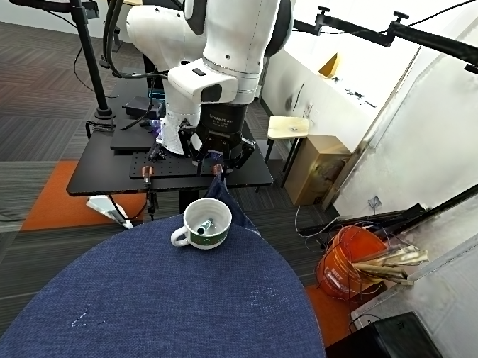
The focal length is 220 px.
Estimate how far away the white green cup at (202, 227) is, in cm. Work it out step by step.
Actual size ≈ 13.1 cm
Edge pixels: (193, 245), (218, 200)
Size in pixels = √((218 - 193)² + (245 - 200)²) = 51 px
Distance from the camera = focal length · actual size / size in pixels = 220 · 13.1 / 51 = 56.5 cm
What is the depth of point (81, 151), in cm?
173.5
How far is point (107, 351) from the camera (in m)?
0.388
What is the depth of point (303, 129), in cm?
161.9
